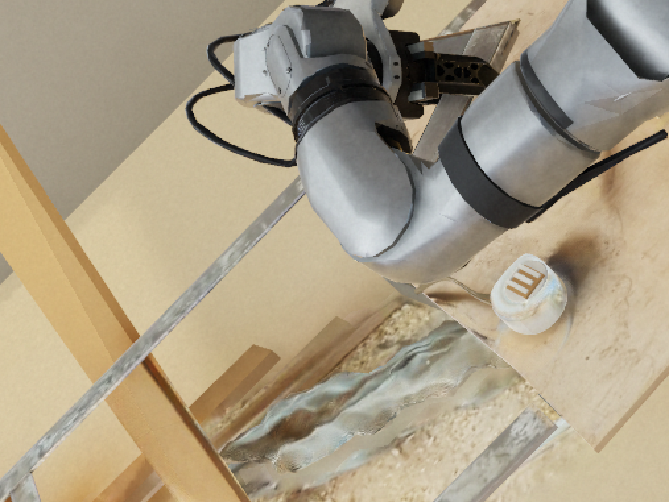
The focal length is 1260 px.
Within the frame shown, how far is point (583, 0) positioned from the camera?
1.980 feet

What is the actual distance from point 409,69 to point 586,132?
0.272 meters

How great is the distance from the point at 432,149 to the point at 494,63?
83 millimetres

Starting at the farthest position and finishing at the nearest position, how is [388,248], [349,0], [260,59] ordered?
[349,0] > [260,59] > [388,248]

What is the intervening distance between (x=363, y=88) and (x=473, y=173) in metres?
0.123

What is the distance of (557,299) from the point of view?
854 millimetres

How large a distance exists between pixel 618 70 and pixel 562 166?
2.38 inches

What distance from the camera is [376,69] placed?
33.77 inches

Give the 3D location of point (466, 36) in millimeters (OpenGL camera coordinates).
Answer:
(104, 170, -992)

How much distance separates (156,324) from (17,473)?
0.646 ft

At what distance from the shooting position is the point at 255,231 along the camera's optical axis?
120.4 centimetres

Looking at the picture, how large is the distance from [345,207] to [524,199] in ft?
0.343

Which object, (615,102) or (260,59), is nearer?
(615,102)

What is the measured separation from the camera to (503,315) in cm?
86.3

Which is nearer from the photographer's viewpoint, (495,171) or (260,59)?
(495,171)

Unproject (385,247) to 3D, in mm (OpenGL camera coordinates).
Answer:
(28, 2, -681)

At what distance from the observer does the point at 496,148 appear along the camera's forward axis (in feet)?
2.085

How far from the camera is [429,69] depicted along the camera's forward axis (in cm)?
87.9

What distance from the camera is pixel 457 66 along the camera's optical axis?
0.888m

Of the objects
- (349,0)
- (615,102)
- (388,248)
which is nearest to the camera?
(615,102)

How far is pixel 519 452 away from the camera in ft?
2.713

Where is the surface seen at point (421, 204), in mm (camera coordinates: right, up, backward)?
(47, 25, -674)
